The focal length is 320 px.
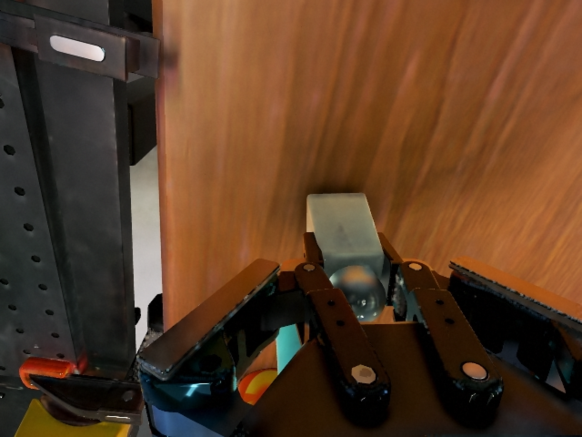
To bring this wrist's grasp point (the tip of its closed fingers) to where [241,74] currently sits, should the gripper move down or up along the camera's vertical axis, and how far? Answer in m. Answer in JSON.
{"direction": "up", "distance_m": 0.089}

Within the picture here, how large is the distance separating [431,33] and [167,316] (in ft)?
0.820

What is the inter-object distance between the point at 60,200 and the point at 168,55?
4.76 inches

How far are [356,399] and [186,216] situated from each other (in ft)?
0.529

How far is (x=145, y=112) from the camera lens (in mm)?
423

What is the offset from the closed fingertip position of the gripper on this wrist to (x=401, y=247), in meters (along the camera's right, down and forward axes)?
(0.047, 0.003, 0.043)

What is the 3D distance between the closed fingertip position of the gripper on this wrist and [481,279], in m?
0.071

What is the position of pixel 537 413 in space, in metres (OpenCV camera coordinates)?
(0.053, 0.042, 0.069)

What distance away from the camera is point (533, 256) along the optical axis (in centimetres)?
22.1

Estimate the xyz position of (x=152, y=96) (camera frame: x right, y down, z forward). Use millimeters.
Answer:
(-190, -168, 436)

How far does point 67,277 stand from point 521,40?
311mm

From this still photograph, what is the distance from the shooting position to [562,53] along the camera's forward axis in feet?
0.518

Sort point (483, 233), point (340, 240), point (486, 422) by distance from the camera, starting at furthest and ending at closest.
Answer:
point (483, 233), point (340, 240), point (486, 422)

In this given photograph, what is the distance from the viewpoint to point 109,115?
17.7 centimetres

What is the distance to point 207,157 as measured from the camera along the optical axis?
0.599 feet

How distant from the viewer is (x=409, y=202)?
19.9 centimetres

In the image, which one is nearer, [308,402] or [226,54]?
[308,402]

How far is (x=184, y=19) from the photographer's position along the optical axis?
0.149 metres

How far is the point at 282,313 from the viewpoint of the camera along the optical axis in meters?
0.121

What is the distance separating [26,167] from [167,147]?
0.081m

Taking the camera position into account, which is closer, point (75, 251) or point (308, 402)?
point (308, 402)

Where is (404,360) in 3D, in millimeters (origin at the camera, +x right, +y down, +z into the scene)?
(30, 37, 83)

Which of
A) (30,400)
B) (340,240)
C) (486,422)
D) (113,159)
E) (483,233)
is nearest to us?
(486,422)

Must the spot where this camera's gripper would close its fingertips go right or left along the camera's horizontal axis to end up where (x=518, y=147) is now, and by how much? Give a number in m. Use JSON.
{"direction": "right", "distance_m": 0.103}

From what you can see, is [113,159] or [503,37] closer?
[503,37]

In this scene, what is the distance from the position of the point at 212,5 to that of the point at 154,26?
3.1 centimetres

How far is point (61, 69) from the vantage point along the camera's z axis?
0.543ft
